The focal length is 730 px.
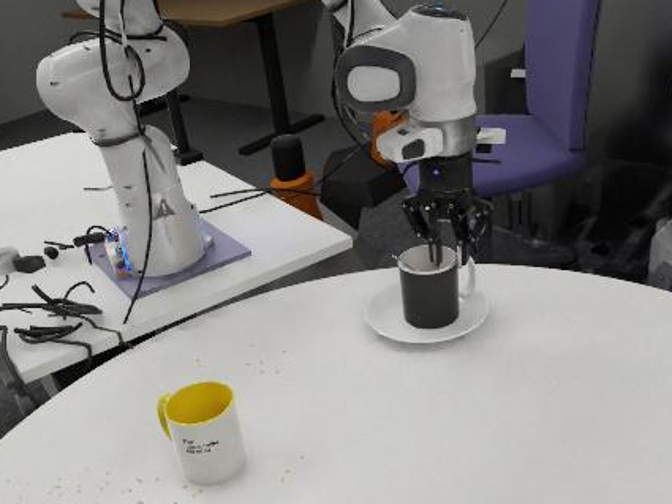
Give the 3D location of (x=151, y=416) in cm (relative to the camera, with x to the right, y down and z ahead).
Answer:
(-25.2, 22.5, 99.6)

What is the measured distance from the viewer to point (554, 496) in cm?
77.7

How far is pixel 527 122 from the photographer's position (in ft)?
7.731

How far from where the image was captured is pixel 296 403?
98.0 cm

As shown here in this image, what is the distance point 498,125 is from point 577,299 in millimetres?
1334

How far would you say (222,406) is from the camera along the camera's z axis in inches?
35.31

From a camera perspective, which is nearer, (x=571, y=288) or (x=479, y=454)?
(x=479, y=454)

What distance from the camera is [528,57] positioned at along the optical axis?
91.97 inches

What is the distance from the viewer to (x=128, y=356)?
3.737ft

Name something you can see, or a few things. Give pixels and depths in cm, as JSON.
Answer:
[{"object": "white mug", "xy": [217, 454], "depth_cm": 83.8}, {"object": "white plate", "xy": [383, 313], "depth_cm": 114.6}]

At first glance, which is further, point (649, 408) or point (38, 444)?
point (38, 444)

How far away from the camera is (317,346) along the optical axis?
1097mm

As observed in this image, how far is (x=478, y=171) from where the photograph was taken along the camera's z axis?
6.680 feet

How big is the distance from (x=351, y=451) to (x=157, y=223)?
0.562 metres

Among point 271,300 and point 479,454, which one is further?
point 271,300

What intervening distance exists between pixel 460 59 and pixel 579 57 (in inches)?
45.56

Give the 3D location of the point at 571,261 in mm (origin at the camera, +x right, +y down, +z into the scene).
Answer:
(818, 34, 2515)

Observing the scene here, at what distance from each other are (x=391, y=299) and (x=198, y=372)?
32.4cm
